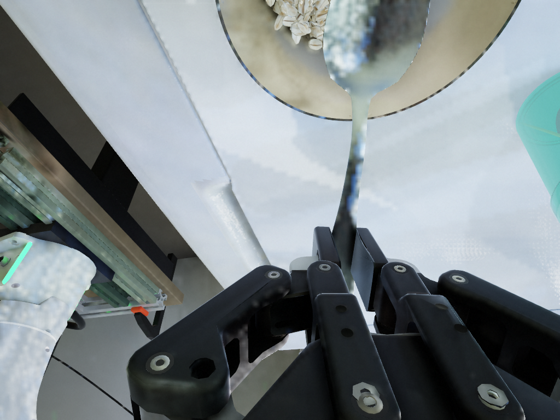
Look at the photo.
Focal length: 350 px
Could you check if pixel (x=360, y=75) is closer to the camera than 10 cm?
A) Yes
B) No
B)
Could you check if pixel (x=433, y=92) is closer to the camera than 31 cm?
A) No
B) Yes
B)
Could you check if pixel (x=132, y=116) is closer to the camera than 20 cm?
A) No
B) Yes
A)
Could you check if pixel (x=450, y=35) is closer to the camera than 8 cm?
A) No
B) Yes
A)
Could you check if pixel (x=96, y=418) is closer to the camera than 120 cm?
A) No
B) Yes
A)
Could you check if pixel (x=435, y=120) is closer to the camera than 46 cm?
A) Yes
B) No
A)
